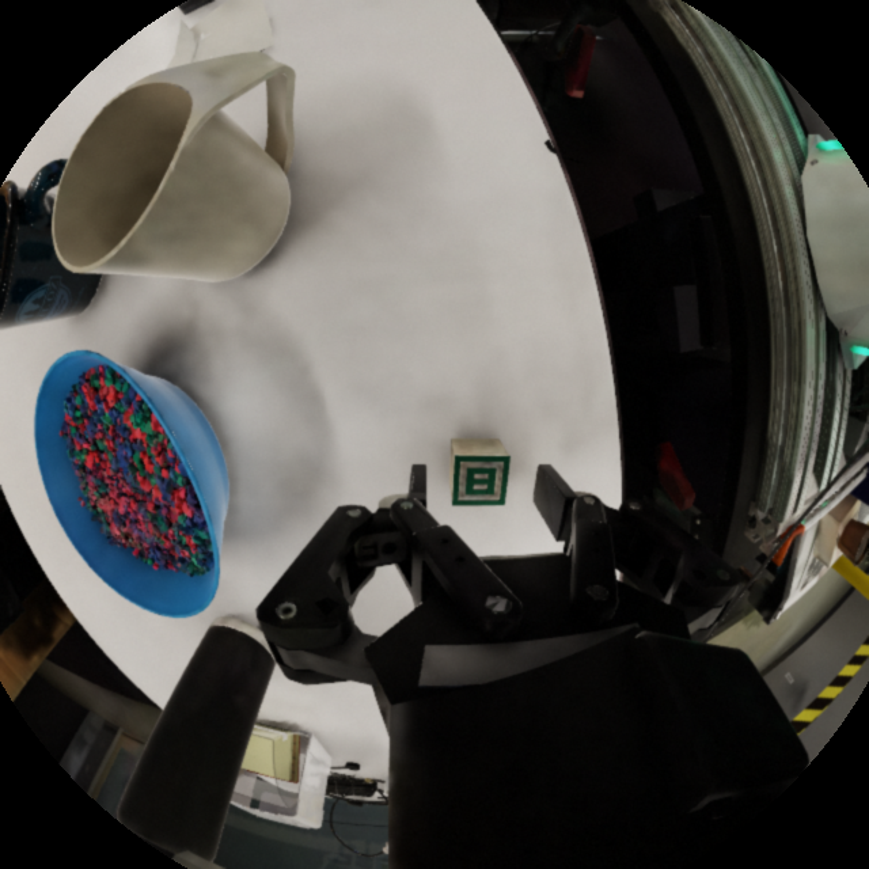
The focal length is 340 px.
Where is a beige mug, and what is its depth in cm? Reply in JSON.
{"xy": [128, 213], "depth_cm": 9.6}
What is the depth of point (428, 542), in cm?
9.3
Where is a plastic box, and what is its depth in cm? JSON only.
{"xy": [302, 759], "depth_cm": 27.6}
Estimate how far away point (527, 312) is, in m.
0.173
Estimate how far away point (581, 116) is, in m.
0.687
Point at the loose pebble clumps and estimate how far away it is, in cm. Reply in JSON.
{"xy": [86, 425], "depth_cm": 14.2}
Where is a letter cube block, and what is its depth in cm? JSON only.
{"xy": [488, 473], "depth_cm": 17.1}
